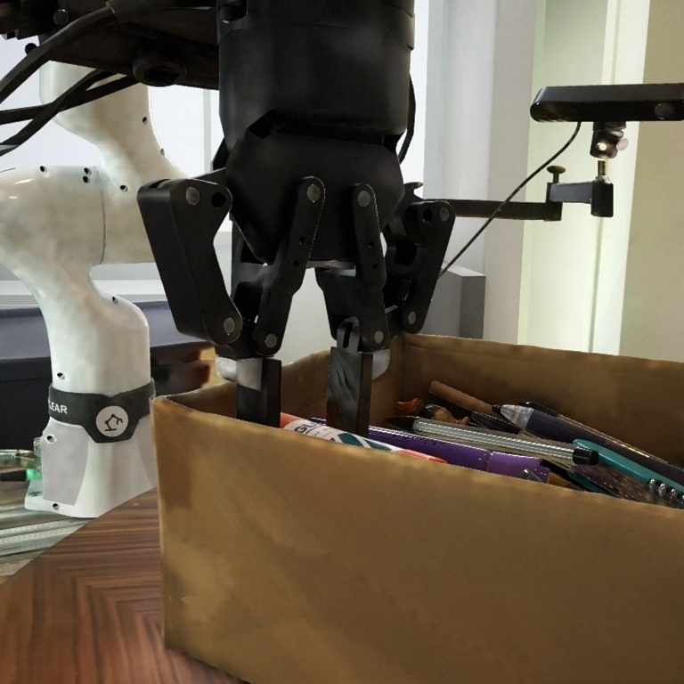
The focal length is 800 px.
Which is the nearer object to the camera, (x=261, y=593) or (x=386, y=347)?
(x=261, y=593)

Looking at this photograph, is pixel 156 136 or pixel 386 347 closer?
pixel 386 347

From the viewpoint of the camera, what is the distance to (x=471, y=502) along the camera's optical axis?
9.58 inches

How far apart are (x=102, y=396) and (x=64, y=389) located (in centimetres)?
4.6

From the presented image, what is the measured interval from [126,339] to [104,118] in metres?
0.239

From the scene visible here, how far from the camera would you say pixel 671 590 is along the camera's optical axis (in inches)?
8.43

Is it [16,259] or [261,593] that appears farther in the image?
[16,259]

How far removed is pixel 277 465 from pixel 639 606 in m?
0.126

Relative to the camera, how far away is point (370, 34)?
279mm

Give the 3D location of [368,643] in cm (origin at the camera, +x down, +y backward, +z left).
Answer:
(10.3, -27.3, -0.9)

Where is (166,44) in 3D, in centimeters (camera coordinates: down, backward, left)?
(-12.6, -33.9, 7.4)

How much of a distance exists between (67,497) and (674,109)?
79.3cm

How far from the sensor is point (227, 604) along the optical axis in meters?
0.310

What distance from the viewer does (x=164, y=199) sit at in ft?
0.881

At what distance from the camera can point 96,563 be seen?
1.352 ft

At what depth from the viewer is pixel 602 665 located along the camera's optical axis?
228 millimetres

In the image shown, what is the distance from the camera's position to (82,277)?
2.823 feet

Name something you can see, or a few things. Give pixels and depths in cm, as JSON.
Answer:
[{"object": "clear pen", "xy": [418, 427], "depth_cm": 43.4}]
